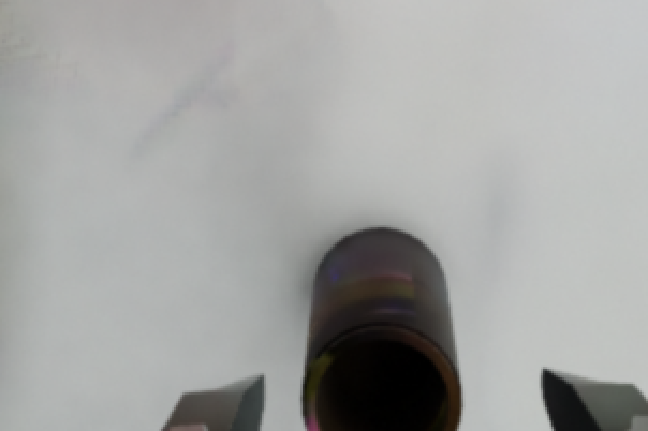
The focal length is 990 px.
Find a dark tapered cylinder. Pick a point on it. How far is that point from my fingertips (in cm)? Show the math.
Where the fingertips would meet: pixel (402, 381), depth ≈ 22.9 cm
Dark tapered cylinder: pixel (378, 311), depth ≈ 29.4 cm
Forward = object depth − fingertip depth = 29.4 − 22.9 = 6.5 cm
Right of the fingertips ≈ -0.5 cm
Down from the fingertips ≈ -0.4 cm
Distance = √(forward² + right² + down²) = √(6.5² + (-0.5)² + (-0.4)²) = 6.5 cm
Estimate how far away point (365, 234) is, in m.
0.425
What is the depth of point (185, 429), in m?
0.149
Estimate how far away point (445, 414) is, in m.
0.292
